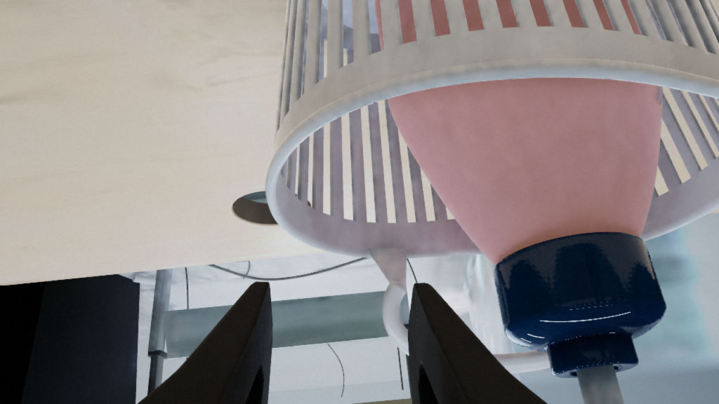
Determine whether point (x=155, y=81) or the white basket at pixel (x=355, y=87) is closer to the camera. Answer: Looks like the white basket at pixel (x=355, y=87).
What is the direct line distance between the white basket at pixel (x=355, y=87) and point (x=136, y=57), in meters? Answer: It's about 0.148 m.
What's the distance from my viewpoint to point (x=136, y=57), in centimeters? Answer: About 22.9 cm.
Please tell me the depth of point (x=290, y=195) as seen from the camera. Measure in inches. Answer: It's 6.7 in away.
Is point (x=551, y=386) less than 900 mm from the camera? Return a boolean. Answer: false
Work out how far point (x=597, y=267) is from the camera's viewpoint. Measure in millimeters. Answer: Looks like 123 mm.
